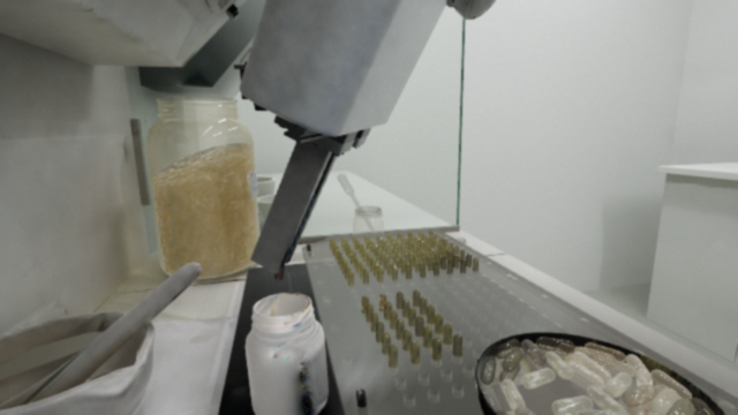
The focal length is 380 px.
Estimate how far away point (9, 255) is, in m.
0.323
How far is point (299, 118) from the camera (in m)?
0.138
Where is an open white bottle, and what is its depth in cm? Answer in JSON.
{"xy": [275, 368], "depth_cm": 23.2}
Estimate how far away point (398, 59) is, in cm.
18.9
